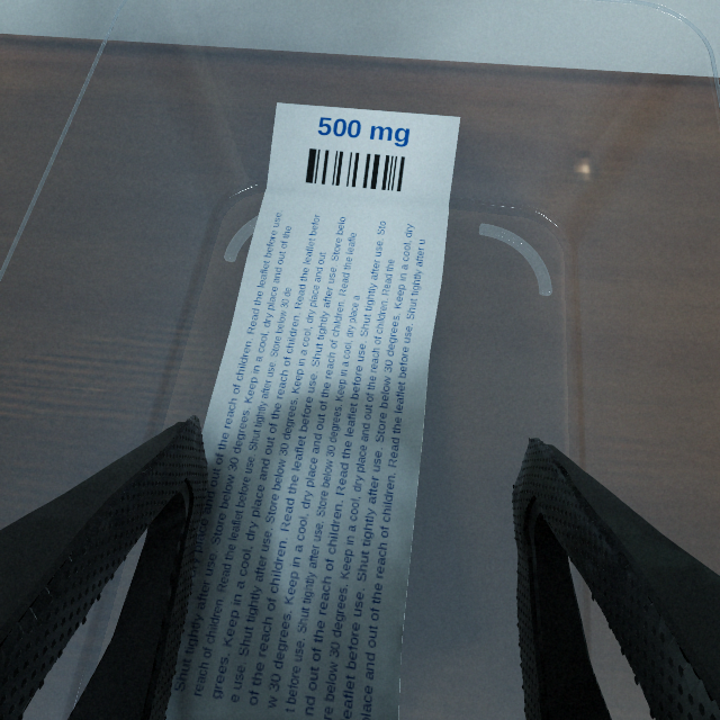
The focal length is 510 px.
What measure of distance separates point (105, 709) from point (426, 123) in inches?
5.43

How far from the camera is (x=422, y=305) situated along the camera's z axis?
121 mm

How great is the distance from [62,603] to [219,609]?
0.052 metres

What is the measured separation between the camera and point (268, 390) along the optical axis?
4.54 inches

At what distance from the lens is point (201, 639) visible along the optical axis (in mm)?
99

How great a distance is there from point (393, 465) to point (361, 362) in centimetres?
2.4

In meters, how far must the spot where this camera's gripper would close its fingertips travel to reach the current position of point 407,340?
0.030

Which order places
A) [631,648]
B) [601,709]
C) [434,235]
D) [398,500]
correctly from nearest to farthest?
[631,648] → [601,709] → [398,500] → [434,235]

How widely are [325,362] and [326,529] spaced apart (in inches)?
1.43

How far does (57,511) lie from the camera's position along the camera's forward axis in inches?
2.46

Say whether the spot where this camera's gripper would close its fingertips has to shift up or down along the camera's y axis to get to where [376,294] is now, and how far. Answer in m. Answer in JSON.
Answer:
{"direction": "up", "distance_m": 0.035}

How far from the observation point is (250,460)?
110mm

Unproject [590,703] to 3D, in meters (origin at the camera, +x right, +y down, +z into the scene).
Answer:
(0.036, 0.054, 0.080)

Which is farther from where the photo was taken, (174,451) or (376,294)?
(376,294)

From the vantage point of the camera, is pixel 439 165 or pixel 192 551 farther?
pixel 439 165

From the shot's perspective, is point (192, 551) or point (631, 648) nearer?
point (631, 648)

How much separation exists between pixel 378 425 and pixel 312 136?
0.077 metres

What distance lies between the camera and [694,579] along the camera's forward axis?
0.056 m

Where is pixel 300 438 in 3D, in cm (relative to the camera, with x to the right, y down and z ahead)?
(-1.3, 1.7, 11.1)

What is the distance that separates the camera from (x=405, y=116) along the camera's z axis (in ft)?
0.429

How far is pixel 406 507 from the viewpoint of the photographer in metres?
0.105

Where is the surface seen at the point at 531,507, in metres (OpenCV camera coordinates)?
(0.031, 0.027, 0.092)

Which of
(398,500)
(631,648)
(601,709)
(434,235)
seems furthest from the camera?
(434,235)

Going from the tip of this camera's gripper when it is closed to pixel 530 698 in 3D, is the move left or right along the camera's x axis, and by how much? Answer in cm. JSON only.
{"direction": "right", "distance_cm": 2.8}

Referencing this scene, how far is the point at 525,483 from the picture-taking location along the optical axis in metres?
0.094

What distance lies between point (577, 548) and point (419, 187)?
9.4 centimetres

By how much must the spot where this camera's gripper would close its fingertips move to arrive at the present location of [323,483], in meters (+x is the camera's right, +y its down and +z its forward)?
(-0.008, 0.007, 0.004)
